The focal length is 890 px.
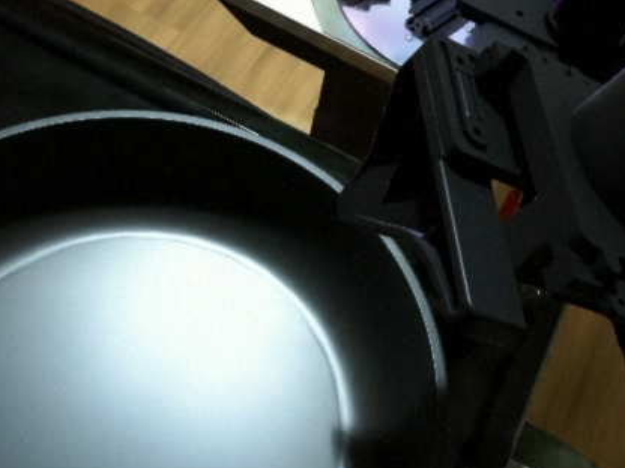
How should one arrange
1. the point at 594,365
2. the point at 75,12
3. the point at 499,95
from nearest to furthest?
the point at 499,95 < the point at 75,12 < the point at 594,365

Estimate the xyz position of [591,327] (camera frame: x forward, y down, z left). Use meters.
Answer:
(1.542, 0.165, -0.489)

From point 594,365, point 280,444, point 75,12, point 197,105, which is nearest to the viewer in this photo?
point 280,444

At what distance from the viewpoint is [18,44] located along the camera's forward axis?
0.535m

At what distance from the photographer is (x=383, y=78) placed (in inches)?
29.31

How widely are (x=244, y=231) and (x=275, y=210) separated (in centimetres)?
2.2

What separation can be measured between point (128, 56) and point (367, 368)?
0.778 ft

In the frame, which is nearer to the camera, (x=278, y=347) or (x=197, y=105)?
(x=278, y=347)

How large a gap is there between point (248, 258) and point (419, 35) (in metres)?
0.361

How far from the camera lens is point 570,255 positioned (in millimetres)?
230

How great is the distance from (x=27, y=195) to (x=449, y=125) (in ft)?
0.850

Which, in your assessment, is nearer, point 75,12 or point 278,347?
point 278,347

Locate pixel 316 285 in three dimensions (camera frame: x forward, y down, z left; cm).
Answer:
(44.8, 2.6, -0.2)

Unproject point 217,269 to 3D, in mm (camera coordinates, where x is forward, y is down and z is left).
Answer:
(453, 18, 48)

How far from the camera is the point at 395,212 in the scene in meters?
0.299

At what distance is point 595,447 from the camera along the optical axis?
1.431 metres

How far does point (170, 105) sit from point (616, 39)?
339 mm

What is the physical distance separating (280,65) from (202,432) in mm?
1390

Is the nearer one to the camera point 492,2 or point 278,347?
point 278,347

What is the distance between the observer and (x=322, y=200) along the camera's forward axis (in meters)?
0.426

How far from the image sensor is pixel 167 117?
16.90 inches

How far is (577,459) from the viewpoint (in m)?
1.353

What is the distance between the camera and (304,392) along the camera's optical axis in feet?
1.394
